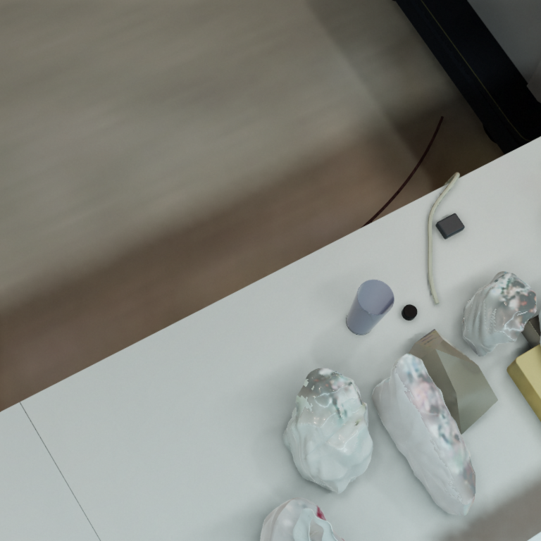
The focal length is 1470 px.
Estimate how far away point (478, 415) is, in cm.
279.7
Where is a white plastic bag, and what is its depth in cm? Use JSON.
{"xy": [424, 432], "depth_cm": 264.6}
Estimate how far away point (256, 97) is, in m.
3.85
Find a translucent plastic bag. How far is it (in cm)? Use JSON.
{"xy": [492, 313], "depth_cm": 279.4}
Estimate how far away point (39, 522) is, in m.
2.54
